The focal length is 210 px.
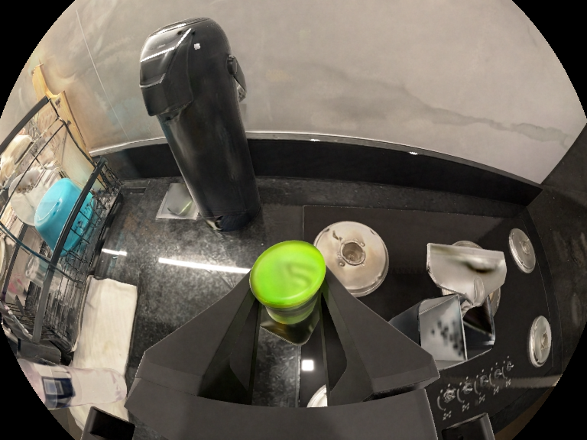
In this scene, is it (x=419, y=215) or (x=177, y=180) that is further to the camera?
(x=177, y=180)

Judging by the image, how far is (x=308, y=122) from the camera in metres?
0.343

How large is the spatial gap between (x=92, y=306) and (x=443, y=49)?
766 mm

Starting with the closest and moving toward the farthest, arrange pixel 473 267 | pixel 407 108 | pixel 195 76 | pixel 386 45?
pixel 195 76 → pixel 473 267 → pixel 386 45 → pixel 407 108

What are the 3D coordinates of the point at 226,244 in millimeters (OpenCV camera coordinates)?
(-114, 42, 352)

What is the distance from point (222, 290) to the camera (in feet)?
1.015

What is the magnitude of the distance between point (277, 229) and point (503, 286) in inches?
19.93

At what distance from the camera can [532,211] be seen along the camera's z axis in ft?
1.275

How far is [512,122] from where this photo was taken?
242 mm

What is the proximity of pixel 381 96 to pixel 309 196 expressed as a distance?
0.226 m

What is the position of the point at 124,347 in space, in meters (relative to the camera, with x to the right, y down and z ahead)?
(-0.287, 0.216, 0.236)

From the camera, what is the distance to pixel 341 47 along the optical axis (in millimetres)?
225

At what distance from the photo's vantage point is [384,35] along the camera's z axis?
19.7 centimetres

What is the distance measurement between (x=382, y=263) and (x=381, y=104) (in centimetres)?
26.3

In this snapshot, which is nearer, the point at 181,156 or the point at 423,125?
the point at 181,156

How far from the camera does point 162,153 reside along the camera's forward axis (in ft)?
1.240

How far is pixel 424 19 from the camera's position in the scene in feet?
0.520
